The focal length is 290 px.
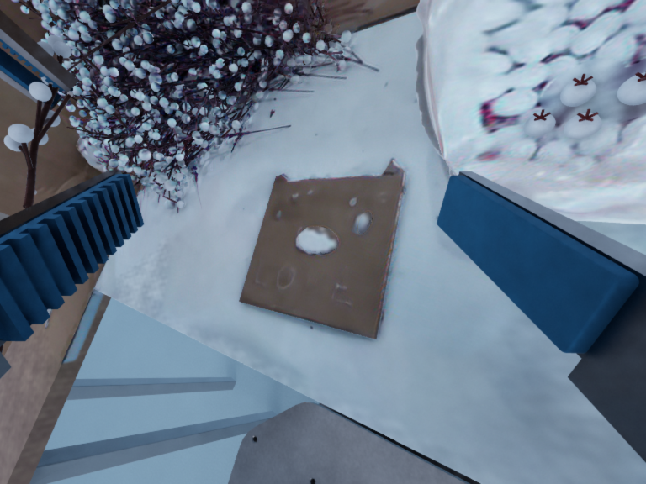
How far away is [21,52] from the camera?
0.154 meters

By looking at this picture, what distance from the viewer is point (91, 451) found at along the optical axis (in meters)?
0.467

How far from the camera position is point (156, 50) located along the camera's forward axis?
1.297 ft

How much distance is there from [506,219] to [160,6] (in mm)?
484

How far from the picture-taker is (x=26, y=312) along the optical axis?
4.4 centimetres

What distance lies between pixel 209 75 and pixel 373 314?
1.404 feet

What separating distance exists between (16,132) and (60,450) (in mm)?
599

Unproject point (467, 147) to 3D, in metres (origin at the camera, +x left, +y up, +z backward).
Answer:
(-0.085, 0.058, -0.190)

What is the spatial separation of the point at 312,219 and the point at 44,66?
0.754ft

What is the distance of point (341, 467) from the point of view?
493 mm

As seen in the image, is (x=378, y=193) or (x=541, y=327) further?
(x=378, y=193)

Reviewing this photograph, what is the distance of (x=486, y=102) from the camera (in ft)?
0.622

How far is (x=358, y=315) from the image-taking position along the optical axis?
235 mm

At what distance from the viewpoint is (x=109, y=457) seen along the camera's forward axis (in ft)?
1.606

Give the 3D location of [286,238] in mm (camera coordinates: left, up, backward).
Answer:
(42, 4, -295)

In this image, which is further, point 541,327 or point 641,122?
point 641,122

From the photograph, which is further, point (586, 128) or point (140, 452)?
point (140, 452)
